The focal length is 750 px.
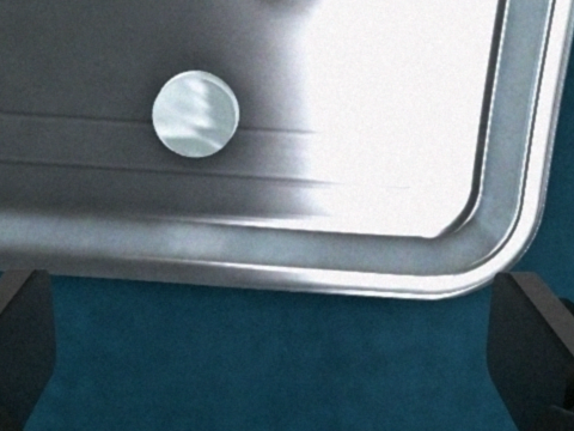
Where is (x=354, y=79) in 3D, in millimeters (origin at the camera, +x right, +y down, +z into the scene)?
(25, -49, 271)

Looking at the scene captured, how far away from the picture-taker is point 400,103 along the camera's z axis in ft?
0.899

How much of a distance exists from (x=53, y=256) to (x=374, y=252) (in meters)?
0.119

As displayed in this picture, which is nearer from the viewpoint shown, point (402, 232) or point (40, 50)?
point (40, 50)

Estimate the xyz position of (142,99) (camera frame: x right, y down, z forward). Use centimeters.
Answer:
(-5.3, -4.2, 27.3)

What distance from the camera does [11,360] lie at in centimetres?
12.3

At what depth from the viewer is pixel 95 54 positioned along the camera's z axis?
0.267 m

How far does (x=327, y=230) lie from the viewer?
28.9 cm

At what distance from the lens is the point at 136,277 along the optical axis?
0.277 metres

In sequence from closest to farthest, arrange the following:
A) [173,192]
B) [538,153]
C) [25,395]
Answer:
[25,395] < [538,153] < [173,192]

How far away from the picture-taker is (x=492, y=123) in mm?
275

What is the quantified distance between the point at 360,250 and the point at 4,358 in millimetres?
181

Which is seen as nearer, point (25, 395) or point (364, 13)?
point (25, 395)

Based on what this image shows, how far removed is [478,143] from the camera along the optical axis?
0.279m

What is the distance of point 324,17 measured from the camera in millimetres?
264

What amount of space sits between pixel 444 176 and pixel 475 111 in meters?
0.027

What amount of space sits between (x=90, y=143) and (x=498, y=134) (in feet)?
0.492

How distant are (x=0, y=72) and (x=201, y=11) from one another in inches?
3.02

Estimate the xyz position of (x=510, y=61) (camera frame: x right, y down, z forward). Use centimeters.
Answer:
(7.9, -5.4, 26.4)

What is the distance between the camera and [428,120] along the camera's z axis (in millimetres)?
276

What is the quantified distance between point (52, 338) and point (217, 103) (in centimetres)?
13.2

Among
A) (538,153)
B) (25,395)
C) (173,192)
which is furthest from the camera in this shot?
(173,192)

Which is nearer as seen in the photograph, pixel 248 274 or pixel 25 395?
pixel 25 395
